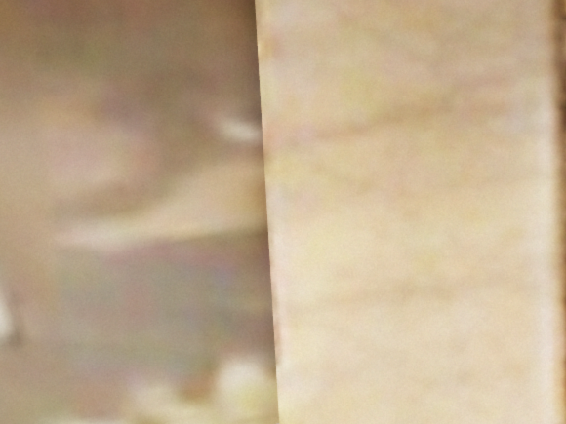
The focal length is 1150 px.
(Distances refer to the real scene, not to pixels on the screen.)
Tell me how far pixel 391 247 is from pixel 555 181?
31mm

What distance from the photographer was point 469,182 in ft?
0.655

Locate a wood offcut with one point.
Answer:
(401, 63)

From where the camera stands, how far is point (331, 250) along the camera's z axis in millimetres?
205

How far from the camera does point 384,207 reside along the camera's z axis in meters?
0.202

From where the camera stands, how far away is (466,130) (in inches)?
7.78

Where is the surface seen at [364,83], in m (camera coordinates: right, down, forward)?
(0.014, -0.022, 0.197)

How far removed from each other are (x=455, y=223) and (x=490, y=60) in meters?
0.029

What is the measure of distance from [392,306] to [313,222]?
0.069 ft

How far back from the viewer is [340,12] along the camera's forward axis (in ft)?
0.638

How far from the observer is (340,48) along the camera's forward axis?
196mm

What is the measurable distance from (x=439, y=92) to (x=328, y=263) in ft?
0.119

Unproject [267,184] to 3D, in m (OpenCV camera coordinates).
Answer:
(-0.003, -0.005, 0.203)

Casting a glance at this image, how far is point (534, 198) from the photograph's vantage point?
200 millimetres

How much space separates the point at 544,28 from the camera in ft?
0.633
